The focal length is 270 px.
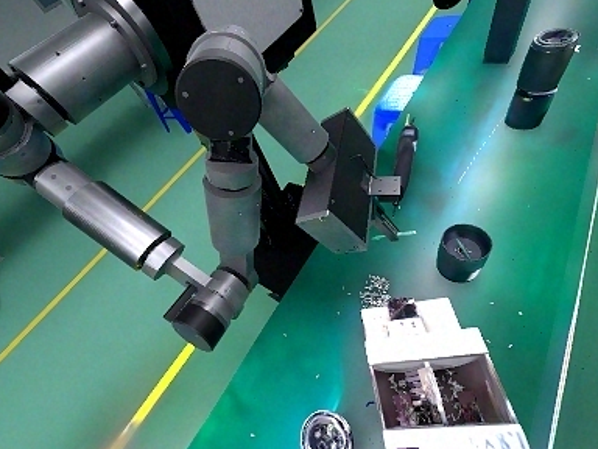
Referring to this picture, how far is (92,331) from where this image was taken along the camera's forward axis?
1590 mm

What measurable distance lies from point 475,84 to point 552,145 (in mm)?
284

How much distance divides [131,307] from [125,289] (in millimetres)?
166

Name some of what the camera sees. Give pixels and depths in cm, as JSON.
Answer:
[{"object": "tall dark grey box", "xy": [510, 16], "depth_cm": 70.3}, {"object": "black handheld screwdriver", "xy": [401, 166], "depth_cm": 63.7}, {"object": "white screw feeder box", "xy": [467, 435], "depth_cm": 27.8}]

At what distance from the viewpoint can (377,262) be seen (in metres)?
0.562

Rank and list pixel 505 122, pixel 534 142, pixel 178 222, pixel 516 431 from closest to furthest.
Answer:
pixel 516 431
pixel 534 142
pixel 505 122
pixel 178 222

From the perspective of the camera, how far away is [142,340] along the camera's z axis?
4.809ft

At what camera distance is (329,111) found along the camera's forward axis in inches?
85.39

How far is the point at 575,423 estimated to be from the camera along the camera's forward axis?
378 mm

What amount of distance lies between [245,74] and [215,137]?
0.047m

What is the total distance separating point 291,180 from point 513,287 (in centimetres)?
149.1

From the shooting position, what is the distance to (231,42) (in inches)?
6.85

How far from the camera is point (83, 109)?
0.325 meters

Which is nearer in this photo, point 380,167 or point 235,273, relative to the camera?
point 235,273

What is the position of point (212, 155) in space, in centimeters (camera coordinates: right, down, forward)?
(-8.0, -6.5, 24.5)

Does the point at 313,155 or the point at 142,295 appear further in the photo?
the point at 142,295

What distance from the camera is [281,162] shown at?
6.490 feet

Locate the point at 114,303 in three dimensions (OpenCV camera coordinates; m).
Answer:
(-1.159, 0.483, 1.665)
